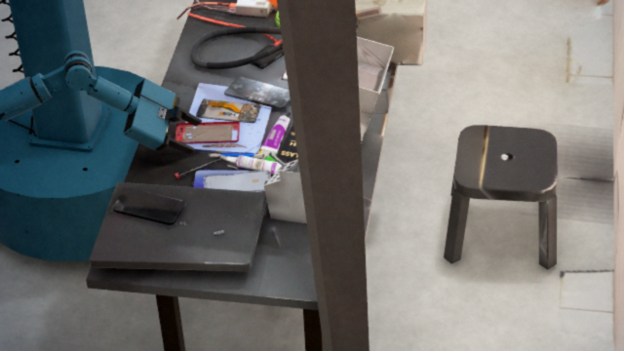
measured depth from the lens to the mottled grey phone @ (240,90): 3.42 m
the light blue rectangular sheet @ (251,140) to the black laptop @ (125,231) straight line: 0.43 m
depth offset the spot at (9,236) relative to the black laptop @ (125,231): 0.67 m
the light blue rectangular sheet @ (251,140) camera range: 3.28 m
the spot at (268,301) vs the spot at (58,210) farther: The spot at (58,210)
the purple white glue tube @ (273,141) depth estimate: 3.28 m
